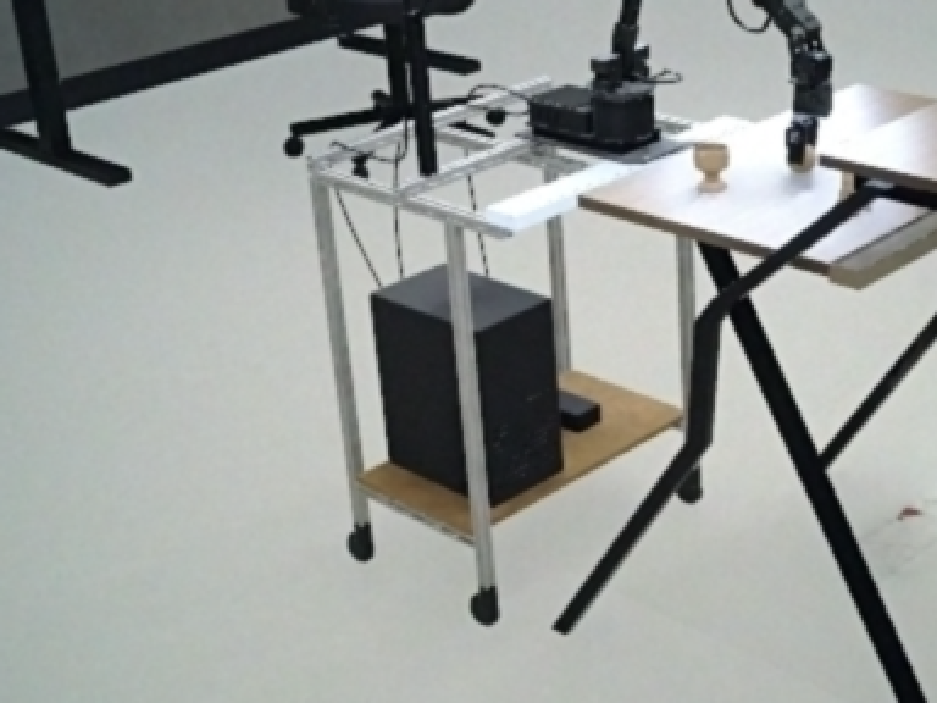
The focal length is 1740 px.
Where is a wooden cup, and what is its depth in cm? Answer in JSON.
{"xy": [716, 162], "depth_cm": 228.1}
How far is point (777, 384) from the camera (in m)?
2.190
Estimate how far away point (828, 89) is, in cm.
227.2
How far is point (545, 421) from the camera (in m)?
2.697
